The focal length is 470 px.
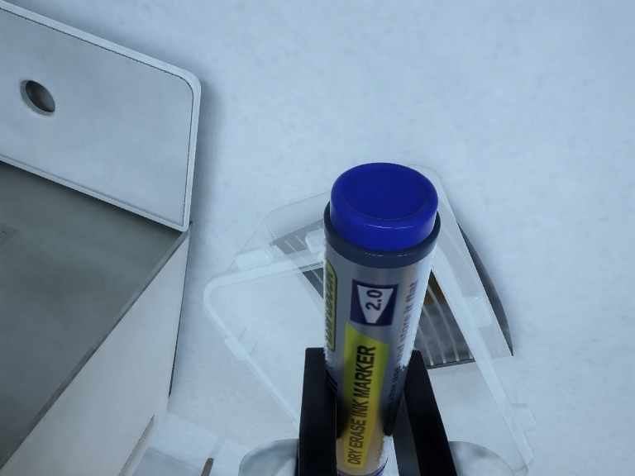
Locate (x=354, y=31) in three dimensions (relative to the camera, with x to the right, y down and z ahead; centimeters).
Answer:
(1.6, -9.2, 21.1)

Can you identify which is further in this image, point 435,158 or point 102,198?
point 102,198

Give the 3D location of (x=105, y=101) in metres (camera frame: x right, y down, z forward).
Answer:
(-0.107, -0.069, 0.240)

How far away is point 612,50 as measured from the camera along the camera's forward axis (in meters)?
0.19

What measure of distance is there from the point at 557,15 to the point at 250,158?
160 mm

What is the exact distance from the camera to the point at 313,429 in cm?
9.5

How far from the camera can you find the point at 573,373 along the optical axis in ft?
0.99

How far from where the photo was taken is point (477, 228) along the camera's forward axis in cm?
25.5

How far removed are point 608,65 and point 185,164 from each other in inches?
7.85

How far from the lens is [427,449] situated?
0.09 meters

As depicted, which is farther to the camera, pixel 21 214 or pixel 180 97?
pixel 21 214

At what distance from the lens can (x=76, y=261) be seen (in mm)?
250

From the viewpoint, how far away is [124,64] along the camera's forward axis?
0.735ft

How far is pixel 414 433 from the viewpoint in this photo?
0.10 m

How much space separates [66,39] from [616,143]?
257 millimetres

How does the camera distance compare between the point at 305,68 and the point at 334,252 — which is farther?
the point at 305,68

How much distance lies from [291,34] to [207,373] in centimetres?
30.1
